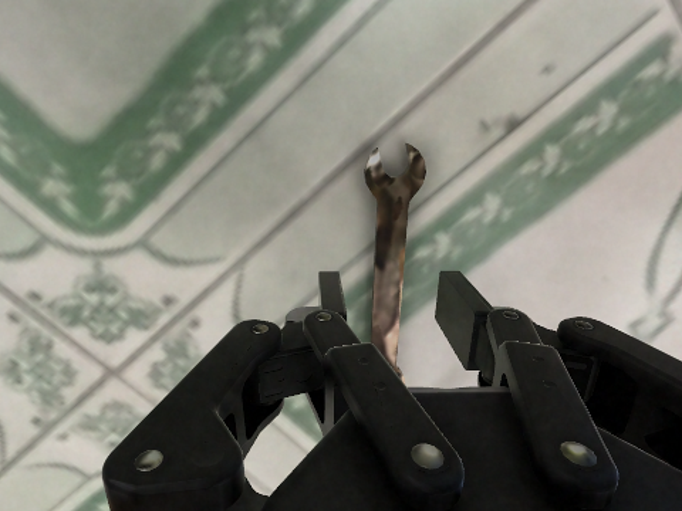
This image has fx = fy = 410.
Q: Along the viewing direction, how far away is the wrench at (390, 311) (cm)?
A: 20.0 cm
Q: Now find how far pixel (428, 457) is from the wrench at (390, 311). (Unit: cm)
A: 13.1 cm
Q: Please estimate how far pixel (586, 484) lies from pixel (478, 467). (Unit: cm)
A: 1.6 cm
Q: How far is it from pixel (249, 379) over to pixel (317, 413) (cm)?
A: 2.1 cm
Q: Depth estimate for pixel (428, 457), please. (Unit: cm)
A: 6.9 cm
Q: Is pixel (249, 379) less than 24 cm away from where the picture was taken? Write 1 for yes and 0 for no.
A: 1
